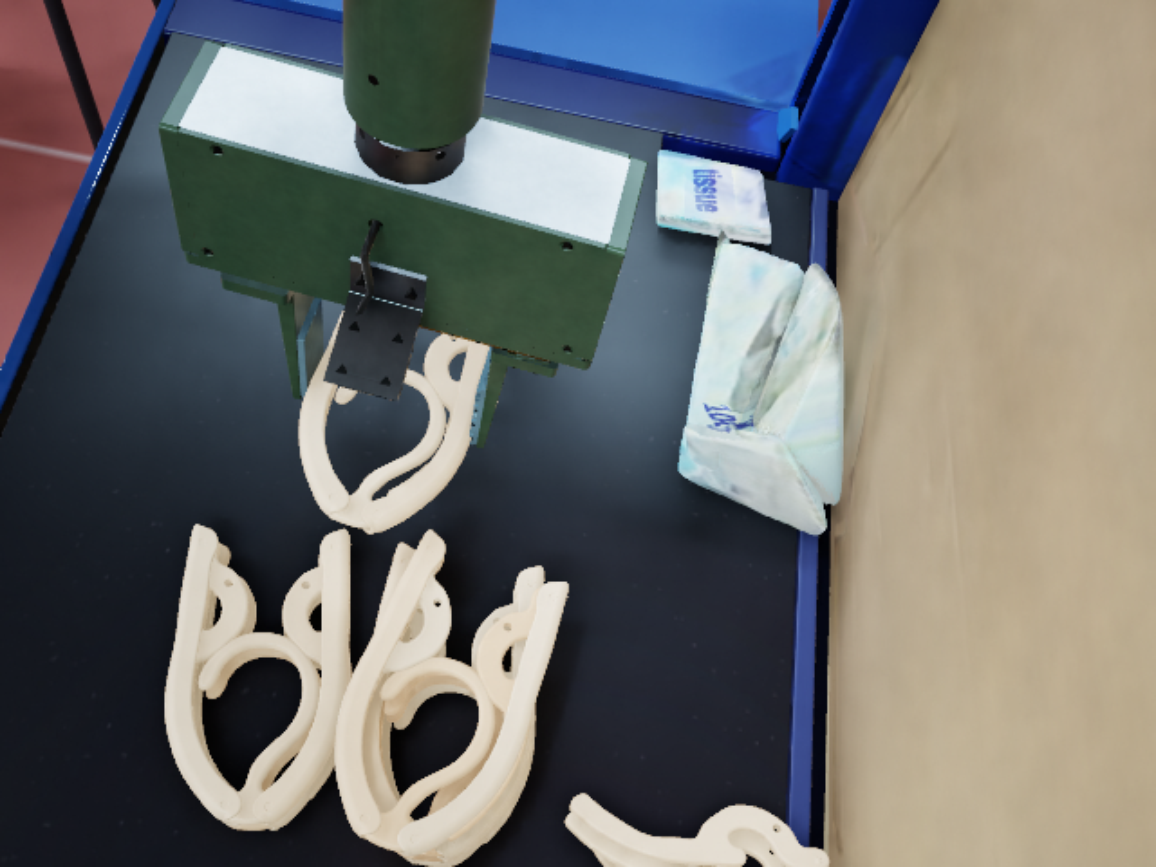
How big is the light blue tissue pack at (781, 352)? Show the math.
True size ≈ 12.8 cm
Opposite edges: (753, 509), (797, 264)
Apparent size = √((797 − 753)² + (509 − 264)²) = 249 px
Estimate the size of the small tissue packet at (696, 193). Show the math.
True size ≈ 6.2 cm
Opposite edges: (657, 187), (767, 206)
Apparent size = √((767 − 657)² + (206 − 187)²) = 112 px
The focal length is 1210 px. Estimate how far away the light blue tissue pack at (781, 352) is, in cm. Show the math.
Distance = focal length × true size / apparent size = 1210 × 12.8 / 249 = 62.2 cm
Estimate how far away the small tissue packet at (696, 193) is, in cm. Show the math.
Distance = focal length × true size / apparent size = 1210 × 6.2 / 112 = 67.0 cm
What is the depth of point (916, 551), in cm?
50.2
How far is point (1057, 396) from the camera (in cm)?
40.3
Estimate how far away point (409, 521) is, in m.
0.574
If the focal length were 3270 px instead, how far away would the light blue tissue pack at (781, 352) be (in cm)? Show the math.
Distance = focal length × true size / apparent size = 3270 × 12.8 / 249 = 168.1 cm
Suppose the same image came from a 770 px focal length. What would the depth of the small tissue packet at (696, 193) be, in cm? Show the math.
Distance = focal length × true size / apparent size = 770 × 6.2 / 112 = 42.6 cm
